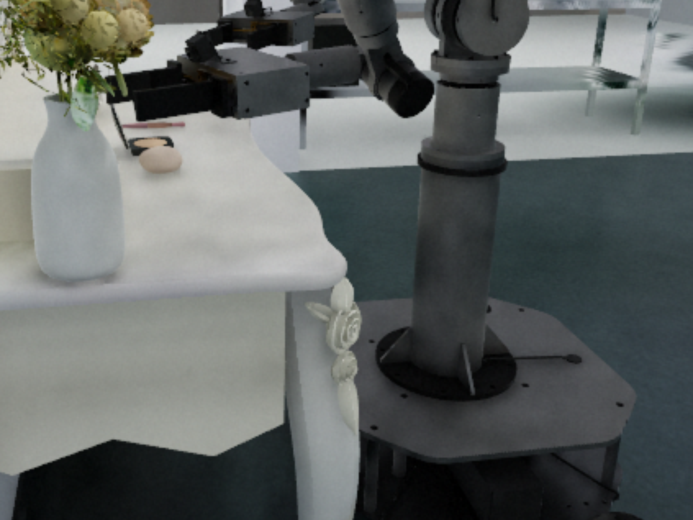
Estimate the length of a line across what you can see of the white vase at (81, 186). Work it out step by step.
Actual span ≈ 8.4 cm
Edges: (31, 190), (121, 184)
Apparent span = √((121 - 31)² + (190 - 184)²) = 90 px
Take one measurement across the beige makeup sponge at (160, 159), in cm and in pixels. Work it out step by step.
Actual span ≈ 6.1 cm
Edges: (139, 159), (183, 159)
Apparent span = 183 - 139 = 44 px
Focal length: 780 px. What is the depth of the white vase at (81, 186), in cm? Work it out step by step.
Distance from the camera = focal length × actual span / apparent span = 780 × 8.4 / 90 = 72.8 cm
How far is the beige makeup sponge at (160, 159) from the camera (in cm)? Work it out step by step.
Distance from the camera = focal length × actual span / apparent span = 780 × 6.1 / 44 = 108.1 cm
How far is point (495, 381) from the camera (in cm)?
135.0
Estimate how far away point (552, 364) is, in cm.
141.8
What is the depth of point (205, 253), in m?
0.83
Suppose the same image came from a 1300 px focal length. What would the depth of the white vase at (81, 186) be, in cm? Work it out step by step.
Distance from the camera = focal length × actual span / apparent span = 1300 × 8.4 / 90 = 121.3 cm
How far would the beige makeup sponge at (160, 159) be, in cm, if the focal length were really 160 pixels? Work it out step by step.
Distance from the camera = focal length × actual span / apparent span = 160 × 6.1 / 44 = 22.2 cm
